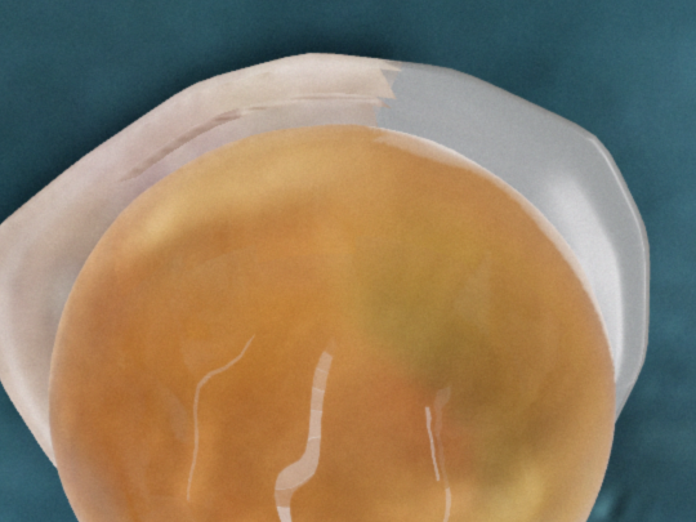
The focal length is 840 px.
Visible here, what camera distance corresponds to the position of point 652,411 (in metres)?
0.14

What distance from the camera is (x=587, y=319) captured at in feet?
0.33

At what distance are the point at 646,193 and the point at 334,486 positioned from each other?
66mm

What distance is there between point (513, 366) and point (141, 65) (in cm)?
6.5

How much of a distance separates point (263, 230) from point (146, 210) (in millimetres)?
18

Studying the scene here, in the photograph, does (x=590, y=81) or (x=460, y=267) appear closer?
(x=460, y=267)

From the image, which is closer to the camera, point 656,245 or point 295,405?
point 295,405

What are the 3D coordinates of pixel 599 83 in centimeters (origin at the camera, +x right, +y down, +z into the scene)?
(3.5, -2.5, 11.7)

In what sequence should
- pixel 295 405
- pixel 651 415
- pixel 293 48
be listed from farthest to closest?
1. pixel 651 415
2. pixel 293 48
3. pixel 295 405

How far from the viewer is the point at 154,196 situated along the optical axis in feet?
0.33

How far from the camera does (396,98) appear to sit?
107 millimetres

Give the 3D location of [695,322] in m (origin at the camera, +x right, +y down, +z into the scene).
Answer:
(0.054, 0.010, 0.131)

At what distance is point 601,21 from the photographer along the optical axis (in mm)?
114

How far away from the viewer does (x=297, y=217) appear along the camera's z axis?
0.292 feet

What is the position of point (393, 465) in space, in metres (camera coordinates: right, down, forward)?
(0.005, 0.021, 0.087)

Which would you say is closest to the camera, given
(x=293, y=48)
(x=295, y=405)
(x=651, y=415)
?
(x=295, y=405)

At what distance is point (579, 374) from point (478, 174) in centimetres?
2.6

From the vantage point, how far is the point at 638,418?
5.43 inches

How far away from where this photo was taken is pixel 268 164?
95mm

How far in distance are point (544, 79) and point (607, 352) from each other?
3.9 cm

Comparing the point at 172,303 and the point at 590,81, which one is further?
the point at 590,81

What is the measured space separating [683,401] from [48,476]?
106 mm

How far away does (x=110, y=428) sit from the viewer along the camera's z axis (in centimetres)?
9.2
